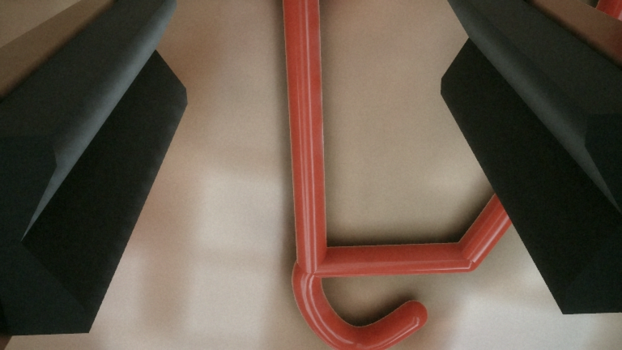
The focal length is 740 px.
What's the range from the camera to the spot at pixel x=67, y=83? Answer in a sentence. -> The camera's distance to the spot at pixel x=67, y=83 comes out to 7.5 cm.
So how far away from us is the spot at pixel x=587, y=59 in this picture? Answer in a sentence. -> The image puts the spot at pixel x=587, y=59 at a depth of 7.6 cm.
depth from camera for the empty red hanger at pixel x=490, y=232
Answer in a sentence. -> The estimated depth of the empty red hanger at pixel x=490, y=232 from the camera is 18.3 cm.
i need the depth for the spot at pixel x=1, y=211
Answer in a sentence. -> The spot at pixel x=1, y=211 lies at roughly 6.4 cm from the camera.
